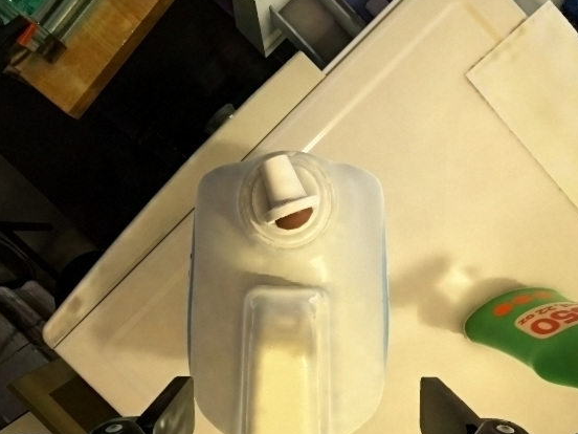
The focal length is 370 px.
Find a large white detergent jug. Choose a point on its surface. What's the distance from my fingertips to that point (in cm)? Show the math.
Where the fingertips would meet: pixel (306, 387), depth ~ 15.1 cm
Large white detergent jug: pixel (265, 390), depth ~ 18.3 cm
Forward = object depth - fingertip depth = 18.3 - 15.1 = 3.2 cm
Right of the fingertips ~ -2.0 cm
Down from the fingertips ~ 1.4 cm
Total distance = sqrt(forward**2 + right**2 + down**2) = sqrt(3.2**2 + (-2.0)**2 + 1.4**2) = 4.0 cm
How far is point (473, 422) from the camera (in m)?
0.10
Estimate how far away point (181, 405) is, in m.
0.12
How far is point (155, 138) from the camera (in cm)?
133.5
